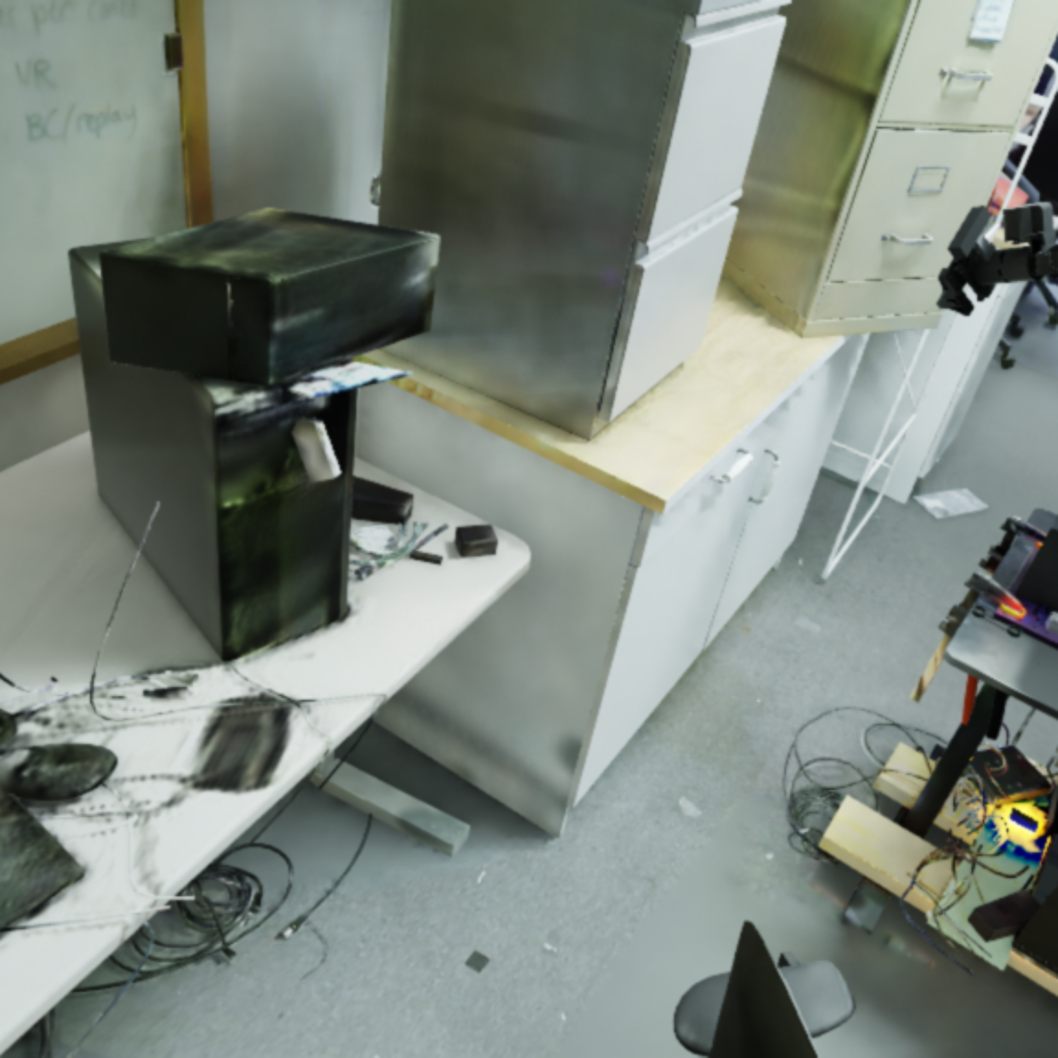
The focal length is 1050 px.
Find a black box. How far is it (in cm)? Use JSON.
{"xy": [191, 287], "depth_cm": 116.1}
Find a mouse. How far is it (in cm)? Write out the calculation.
Location: (65, 761)
Opposite edges: (53, 744), (53, 800)
Size in pixels = 800 − 744 = 56 px
Actual size ≈ 6.9 cm
Distance = focal length × actual size / size in pixels = 1050 × 6.9 / 56 = 129.4 cm
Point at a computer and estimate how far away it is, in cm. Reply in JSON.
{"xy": [276, 517], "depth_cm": 134.6}
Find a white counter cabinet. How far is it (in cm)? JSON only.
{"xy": [641, 669], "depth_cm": 208.5}
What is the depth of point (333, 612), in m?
1.529
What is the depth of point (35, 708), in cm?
130.9
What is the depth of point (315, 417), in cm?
130.0
